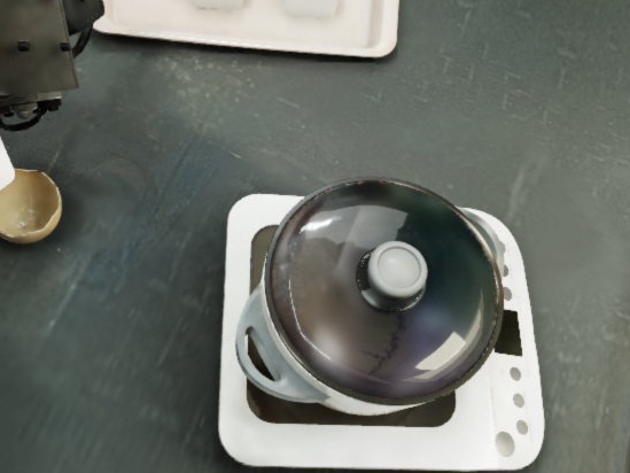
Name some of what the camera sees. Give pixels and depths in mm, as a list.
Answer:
- white toy pot (272, 354): 331 mm
- smoked pot lid (372, 255): 322 mm

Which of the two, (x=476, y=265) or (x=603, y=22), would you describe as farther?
(x=603, y=22)

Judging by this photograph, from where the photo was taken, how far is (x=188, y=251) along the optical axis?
1.420 feet

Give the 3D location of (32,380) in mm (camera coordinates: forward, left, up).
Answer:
(387, 154, -79)

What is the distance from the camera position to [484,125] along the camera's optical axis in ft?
1.666

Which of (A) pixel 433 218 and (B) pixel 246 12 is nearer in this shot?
(A) pixel 433 218

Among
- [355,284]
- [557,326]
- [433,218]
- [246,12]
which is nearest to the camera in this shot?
[355,284]

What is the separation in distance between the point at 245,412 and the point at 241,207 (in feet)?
0.386

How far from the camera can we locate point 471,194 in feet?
1.582

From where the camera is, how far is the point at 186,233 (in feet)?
1.436

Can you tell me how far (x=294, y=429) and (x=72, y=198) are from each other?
197mm

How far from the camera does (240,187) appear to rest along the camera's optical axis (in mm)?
457

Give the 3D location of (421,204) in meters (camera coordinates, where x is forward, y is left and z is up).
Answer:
(0.355, -0.053, 0.016)

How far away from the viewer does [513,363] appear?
407 mm

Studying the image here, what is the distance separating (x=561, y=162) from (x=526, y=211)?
5.1cm

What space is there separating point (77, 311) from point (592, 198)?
34.5 cm

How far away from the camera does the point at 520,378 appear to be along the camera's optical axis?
1.330 ft

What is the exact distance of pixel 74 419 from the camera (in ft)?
1.255
